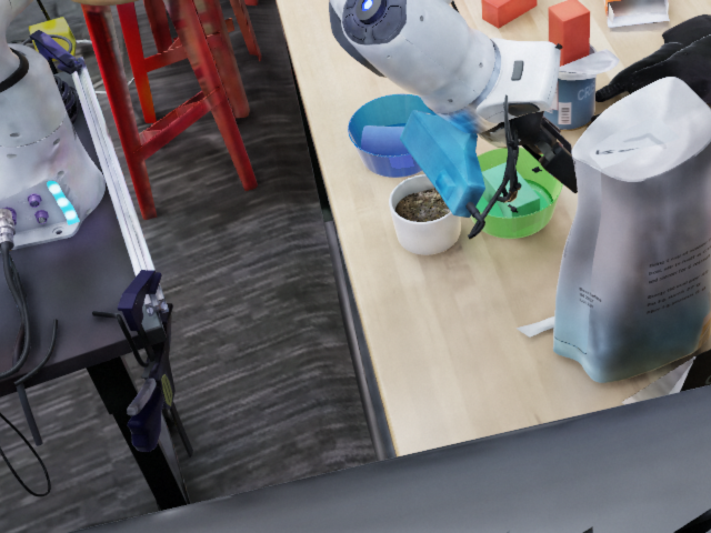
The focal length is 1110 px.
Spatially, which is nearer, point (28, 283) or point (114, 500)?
point (28, 283)

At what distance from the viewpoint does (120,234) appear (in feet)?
4.893

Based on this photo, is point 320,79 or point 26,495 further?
point 26,495

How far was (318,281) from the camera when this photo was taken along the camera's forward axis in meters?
2.612

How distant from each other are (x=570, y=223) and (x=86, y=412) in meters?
1.447

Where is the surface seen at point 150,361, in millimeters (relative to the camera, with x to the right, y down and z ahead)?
(-256, 119, 1394)

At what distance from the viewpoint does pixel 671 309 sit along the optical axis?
105.4cm

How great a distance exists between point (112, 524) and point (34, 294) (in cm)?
101.0

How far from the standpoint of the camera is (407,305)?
122.2cm

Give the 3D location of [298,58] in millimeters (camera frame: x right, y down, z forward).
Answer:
(-80, -292, 1563)

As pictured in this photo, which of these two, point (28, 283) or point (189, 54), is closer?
point (28, 283)

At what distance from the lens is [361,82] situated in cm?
150.6

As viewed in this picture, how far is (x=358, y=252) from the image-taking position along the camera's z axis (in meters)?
1.288

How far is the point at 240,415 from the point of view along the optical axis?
234.5 cm

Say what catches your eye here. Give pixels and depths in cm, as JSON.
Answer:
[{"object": "stool", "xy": [167, 57], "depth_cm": 290.7}, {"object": "white round container", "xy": [411, 232], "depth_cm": 124.4}]

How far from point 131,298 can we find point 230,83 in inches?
67.76

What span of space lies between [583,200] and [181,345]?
164.8 centimetres

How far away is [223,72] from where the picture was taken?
2.931 meters
